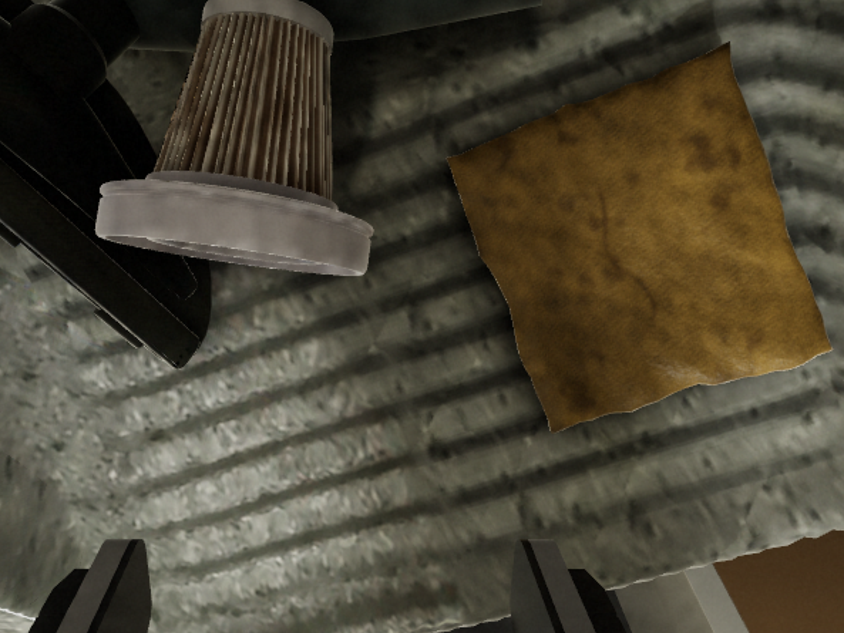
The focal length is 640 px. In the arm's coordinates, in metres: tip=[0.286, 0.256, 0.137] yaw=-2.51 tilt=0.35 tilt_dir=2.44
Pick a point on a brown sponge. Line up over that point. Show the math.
Brown sponge: pixel (692, 288)
Spot straight below the gripper: (309, 243)
Gap right in the picture ≈ 0.156 m
Gap up in the picture ≈ -0.035 m
Picture right, in the arm's axes = (cos(yaw), sin(yaw)) = (cos(-2.51), sin(-2.51)) = (-0.807, -0.590)
Picture up, in the arm's axes = (-sin(yaw), cos(yaw)) = (0.590, -0.807)
Move = gap right × picture right + gap up × picture up = 0.156 × (-0.807, -0.590) + (-0.035) × (0.590, -0.807) = (-0.147, -0.064) m
Goal = tip + move = (0.286, 0.256) + (-0.147, -0.064) = (0.139, 0.192) m
Distance to move = √((-0.147)² + (-0.064)²) = 0.160 m
Already lined up (within 0.02 m)? 0.160 ≥ 0.02, so no
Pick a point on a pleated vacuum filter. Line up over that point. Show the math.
Pleated vacuum filter: pixel (275, 204)
Spot straight below the gripper: (309, 243)
Gap right in the picture ≈ -0.011 m
Gap up in the picture ≈ 0.026 m
Picture right, in the arm's axes = (cos(yaw), sin(yaw)) = (cos(-2.51), sin(-2.51)) = (-0.807, -0.590)
Picture up, in the arm's axes = (-sin(yaw), cos(yaw)) = (0.590, -0.807)
Move = gap right × picture right + gap up × picture up = -0.011 × (-0.807, -0.590) + 0.026 × (0.590, -0.807) = (0.024, -0.014) m
Goal = tip + move = (0.286, 0.256) + (0.024, -0.014) = (0.310, 0.242) m
Distance to move = √(0.024² + (-0.014)²) = 0.028 m
Already lined up (within 0.02 m)? 0.028 ≥ 0.02, so no
